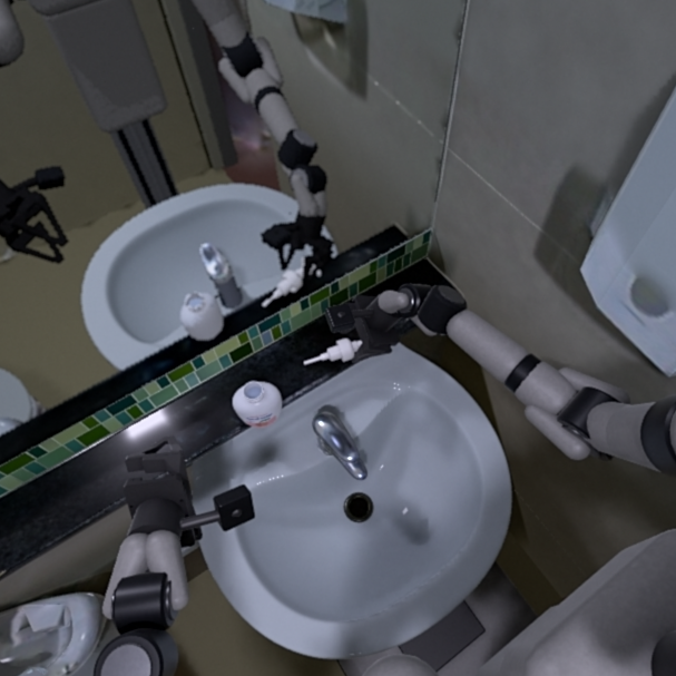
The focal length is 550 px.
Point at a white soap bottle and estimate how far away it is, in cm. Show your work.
Pixel: (261, 395)
Opposite edges: (233, 404), (281, 404)
Span in the image = 281 − 233 = 48 px
Physical span ≈ 8.5 cm
Depth = focal length × physical span ÷ span in the image = 550 × 8.5 ÷ 48 = 97.4 cm
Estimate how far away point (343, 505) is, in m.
1.166
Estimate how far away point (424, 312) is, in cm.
86.1
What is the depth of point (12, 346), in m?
0.718
